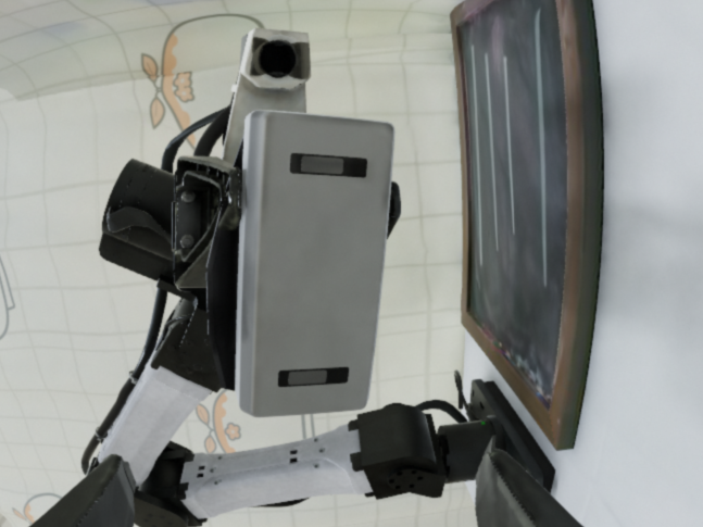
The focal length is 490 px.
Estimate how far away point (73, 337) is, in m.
0.663
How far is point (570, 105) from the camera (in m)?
0.283
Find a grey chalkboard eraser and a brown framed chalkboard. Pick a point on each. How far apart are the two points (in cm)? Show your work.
Grey chalkboard eraser: at (290, 342), depth ≈ 16.8 cm
Brown framed chalkboard: at (550, 247), depth ≈ 35.0 cm
Difference across the image ≈ 20.8 cm
Depth difference = 35.0 - 16.8 = 18.2 cm
Straight-line distance = sqrt(difference across the image^2 + depth difference^2) = sqrt(20.8^2 + 18.2^2) = 27.6 cm
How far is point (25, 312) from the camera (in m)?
0.656
